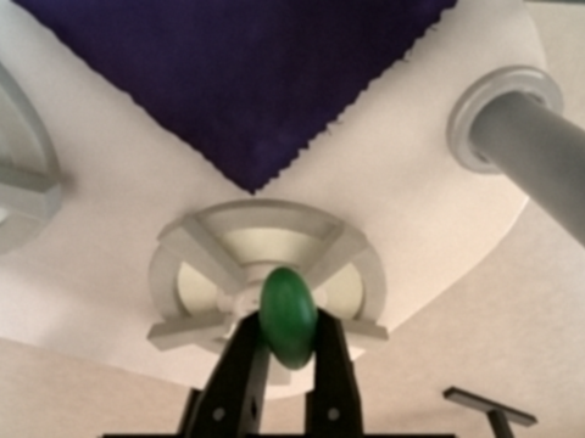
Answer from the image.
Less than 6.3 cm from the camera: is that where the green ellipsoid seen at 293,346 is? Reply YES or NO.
NO
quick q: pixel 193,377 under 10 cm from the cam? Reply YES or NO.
NO
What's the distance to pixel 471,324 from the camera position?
approx. 113.2 cm
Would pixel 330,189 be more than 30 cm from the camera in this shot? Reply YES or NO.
NO
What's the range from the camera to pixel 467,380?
approx. 137.2 cm
